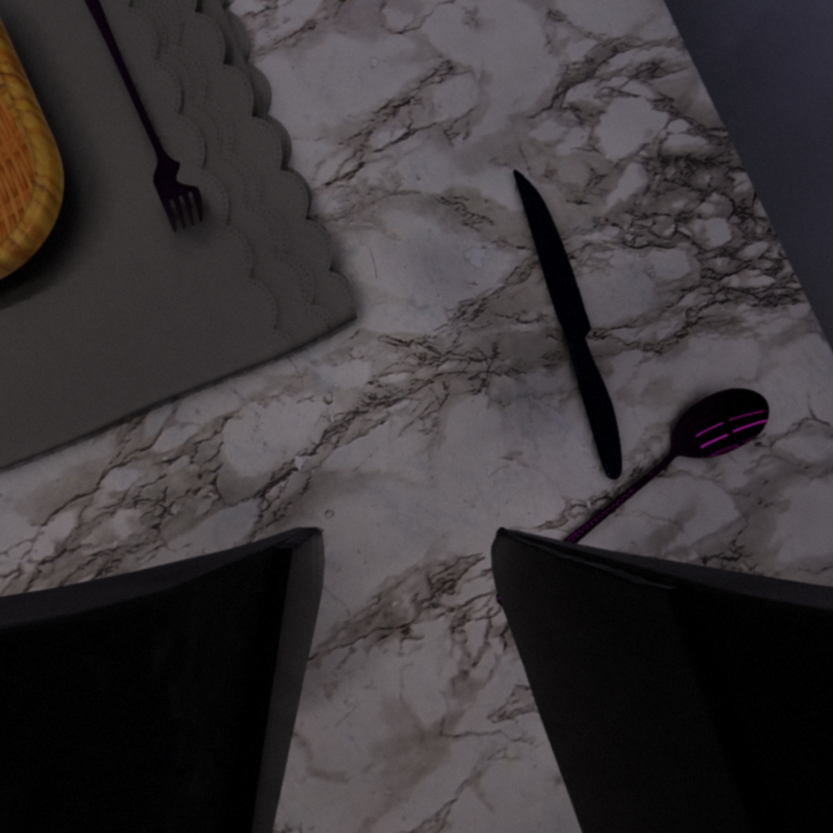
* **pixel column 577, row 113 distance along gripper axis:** 26.1 cm
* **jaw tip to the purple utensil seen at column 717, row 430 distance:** 26.0 cm
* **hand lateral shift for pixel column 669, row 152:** 19.7 cm right
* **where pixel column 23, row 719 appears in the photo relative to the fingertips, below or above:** below
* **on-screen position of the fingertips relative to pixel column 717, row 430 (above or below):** below
